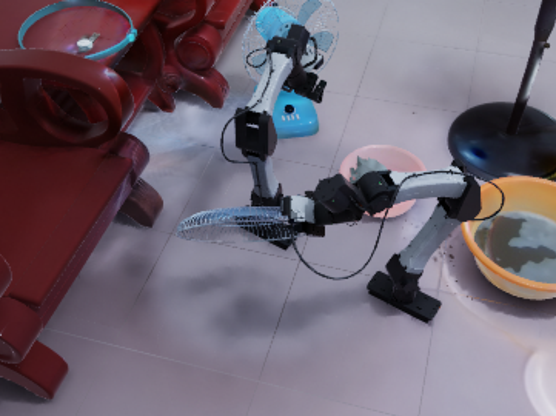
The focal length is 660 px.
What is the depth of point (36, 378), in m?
1.58
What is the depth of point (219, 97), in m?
2.35
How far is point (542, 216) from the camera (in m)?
1.99
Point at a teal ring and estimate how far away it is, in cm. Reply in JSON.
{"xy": [96, 57], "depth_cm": 184.9}
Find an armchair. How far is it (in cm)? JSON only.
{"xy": [43, 194], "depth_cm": 171.1}
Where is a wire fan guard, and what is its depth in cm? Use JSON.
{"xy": [236, 214], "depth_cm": 166.0}
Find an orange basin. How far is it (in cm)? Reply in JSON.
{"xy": [538, 258], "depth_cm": 187.6}
